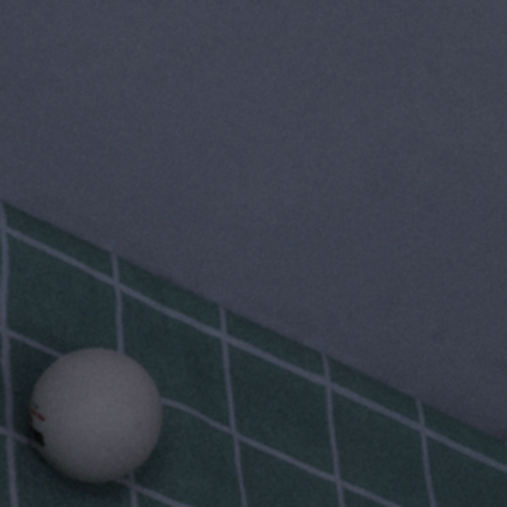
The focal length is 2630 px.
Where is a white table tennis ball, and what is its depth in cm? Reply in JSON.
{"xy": [100, 398], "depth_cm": 76.8}
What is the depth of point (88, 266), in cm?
85.4
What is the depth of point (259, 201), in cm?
86.0
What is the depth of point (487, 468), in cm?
95.9
